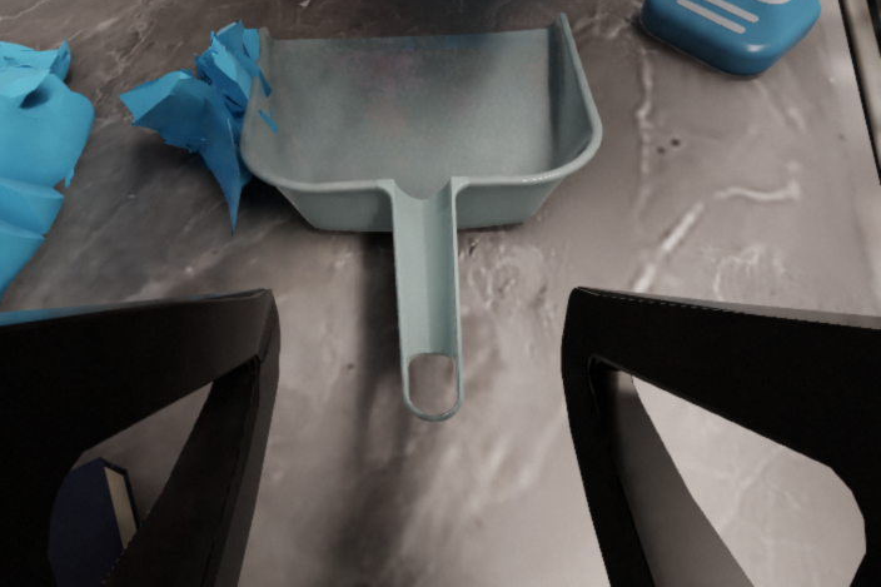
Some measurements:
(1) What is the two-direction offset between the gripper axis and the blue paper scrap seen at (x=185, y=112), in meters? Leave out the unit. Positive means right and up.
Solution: -0.07, 0.03
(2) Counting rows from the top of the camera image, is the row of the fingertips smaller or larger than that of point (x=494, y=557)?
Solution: Smaller
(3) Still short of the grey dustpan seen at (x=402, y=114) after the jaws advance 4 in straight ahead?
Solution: Yes
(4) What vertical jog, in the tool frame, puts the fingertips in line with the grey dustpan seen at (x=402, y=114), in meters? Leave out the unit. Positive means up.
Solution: 0.02
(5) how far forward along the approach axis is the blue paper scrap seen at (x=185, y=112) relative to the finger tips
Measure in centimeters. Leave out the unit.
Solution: 9
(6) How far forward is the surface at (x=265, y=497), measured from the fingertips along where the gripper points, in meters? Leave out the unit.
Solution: 0.03
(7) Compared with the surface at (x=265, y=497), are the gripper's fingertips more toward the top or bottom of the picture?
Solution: Top
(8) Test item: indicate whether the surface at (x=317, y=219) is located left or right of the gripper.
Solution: left
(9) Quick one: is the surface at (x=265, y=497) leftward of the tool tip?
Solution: Yes
